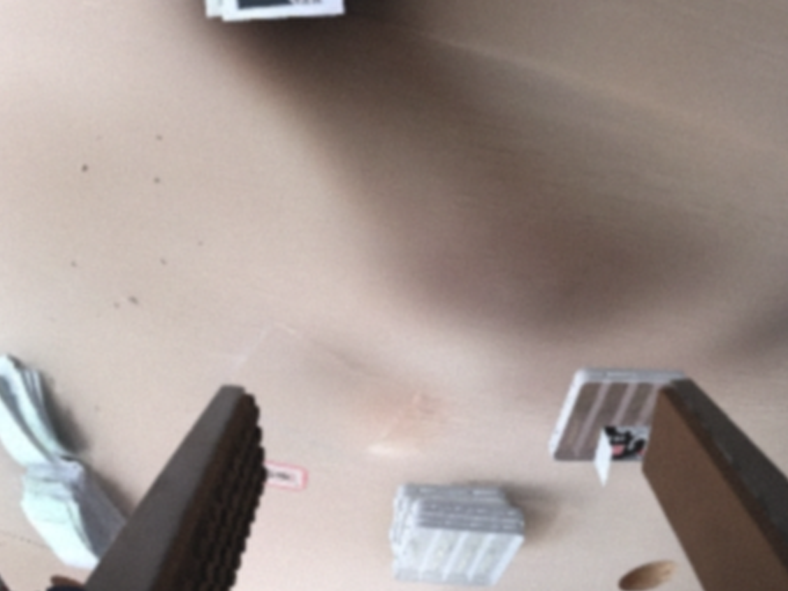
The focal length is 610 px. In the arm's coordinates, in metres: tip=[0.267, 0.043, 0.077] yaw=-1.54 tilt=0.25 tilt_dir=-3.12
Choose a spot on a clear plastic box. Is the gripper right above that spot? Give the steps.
Clear plastic box: at (455, 545)
Spot straight below the gripper: (434, 149)
Error right in the picture ≈ 0.018 m
Error up in the picture ≈ -0.223 m
Picture right, in the arm's axes = (cos(yaw), sin(yaw)) = (cos(-1.54), sin(-1.54)) = (0.031, -1.000)
Picture up, in the arm's axes = (-sin(yaw), cos(yaw)) = (1.000, 0.031)
Move = error right · picture right + error up · picture up = 0.018 · (0.031, -1.000) + (-0.223) · (1.000, 0.031) = (-0.222, -0.025) m
Goal = tip + move = (0.267, 0.043) + (-0.222, -0.025) = (0.045, 0.018) m
Length of the move = √((-0.222)² + (-0.025)²) = 0.223 m
Lined up (within 0.02 m)? 0.223 ≥ 0.02, so no
